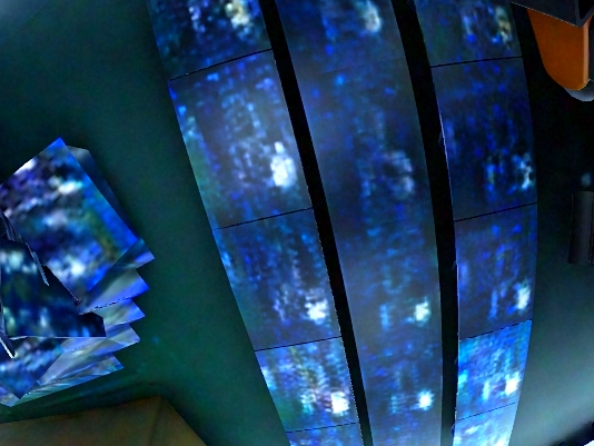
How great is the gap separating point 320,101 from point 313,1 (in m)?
0.025

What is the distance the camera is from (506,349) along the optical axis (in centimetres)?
10.7

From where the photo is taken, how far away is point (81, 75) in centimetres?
9.6

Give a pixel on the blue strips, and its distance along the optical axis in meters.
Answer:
[383,225], 0.095 meters

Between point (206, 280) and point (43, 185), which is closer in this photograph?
point (43, 185)

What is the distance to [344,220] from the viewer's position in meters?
0.095

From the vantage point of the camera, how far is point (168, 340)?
0.413 feet

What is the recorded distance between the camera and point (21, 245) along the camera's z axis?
0.281ft

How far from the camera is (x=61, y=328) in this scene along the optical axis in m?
0.090

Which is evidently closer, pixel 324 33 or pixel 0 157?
pixel 324 33

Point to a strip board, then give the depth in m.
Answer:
[491,304], 0.102 m

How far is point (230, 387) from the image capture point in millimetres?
132

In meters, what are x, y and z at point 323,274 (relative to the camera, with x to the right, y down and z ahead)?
(0.007, 0.014, 0.100)

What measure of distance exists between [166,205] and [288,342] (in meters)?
0.056

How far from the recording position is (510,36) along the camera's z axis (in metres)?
0.077

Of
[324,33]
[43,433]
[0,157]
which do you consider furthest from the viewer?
[43,433]

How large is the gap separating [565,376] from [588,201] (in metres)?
0.092

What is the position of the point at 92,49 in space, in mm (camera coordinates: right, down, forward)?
(-62, -54, 93)

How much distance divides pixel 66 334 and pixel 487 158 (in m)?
0.128
